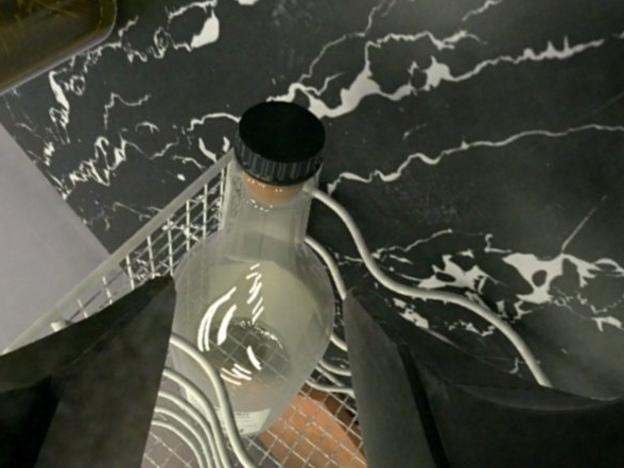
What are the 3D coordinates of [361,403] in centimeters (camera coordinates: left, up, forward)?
(-1.3, -4.4, 12.7)

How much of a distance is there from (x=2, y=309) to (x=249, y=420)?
0.33 metres

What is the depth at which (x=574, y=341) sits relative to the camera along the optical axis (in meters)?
0.21

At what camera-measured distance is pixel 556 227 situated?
0.18 meters

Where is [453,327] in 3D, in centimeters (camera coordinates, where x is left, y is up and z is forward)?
(-7.3, -4.8, 25.3)

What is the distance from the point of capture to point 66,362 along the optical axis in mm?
76

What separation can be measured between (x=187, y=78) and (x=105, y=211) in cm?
25.3

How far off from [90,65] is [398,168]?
213 mm

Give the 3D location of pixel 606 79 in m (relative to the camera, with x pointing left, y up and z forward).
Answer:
(-0.083, 0.044, 0.138)

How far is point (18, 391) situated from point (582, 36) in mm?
154

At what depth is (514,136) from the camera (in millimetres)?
164

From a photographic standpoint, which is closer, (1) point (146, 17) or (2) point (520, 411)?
(2) point (520, 411)

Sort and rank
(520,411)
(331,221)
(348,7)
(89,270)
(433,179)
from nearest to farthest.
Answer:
(520,411) < (348,7) < (433,179) < (331,221) < (89,270)

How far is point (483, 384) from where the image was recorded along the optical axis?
0.254ft

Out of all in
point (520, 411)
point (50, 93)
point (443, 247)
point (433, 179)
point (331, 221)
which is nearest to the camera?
point (520, 411)

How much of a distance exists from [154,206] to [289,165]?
262 mm

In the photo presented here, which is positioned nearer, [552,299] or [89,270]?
[552,299]

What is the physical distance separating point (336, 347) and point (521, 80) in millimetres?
240

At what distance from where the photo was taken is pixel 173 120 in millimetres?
277

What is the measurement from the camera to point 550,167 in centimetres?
16.5

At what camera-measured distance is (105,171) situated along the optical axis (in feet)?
1.26

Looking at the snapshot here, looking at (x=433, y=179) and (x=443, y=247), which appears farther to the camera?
(x=443, y=247)

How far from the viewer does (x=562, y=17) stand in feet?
0.44
